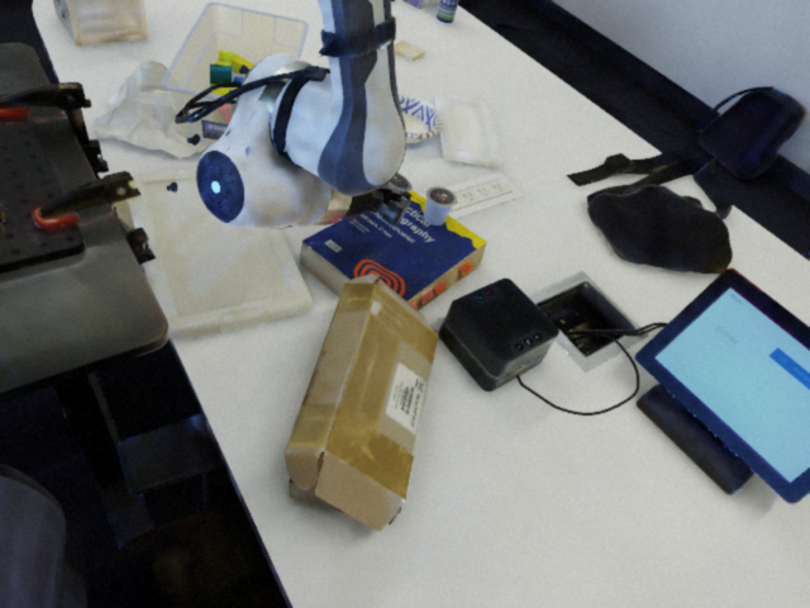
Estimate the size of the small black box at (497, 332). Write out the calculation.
Physical size ≈ 14.0 cm
Opposite edges: (465, 295), (529, 369)
Apparent size = √((529 − 465)² + (369 − 295)²) = 98 px
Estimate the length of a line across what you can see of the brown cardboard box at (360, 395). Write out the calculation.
Physical size ≈ 14.3 cm
Opposite edges: (311, 378), (421, 418)
Apparent size = √((421 − 311)² + (418 − 378)²) = 117 px
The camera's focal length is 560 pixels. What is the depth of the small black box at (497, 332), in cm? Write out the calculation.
Depth = focal length × physical size / apparent size = 560 × 14.0 / 98 = 80.0 cm
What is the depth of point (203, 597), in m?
0.800
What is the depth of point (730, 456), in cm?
76.8
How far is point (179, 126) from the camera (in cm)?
99.0
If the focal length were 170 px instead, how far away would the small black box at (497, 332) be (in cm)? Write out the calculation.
Depth = focal length × physical size / apparent size = 170 × 14.0 / 98 = 24.3 cm
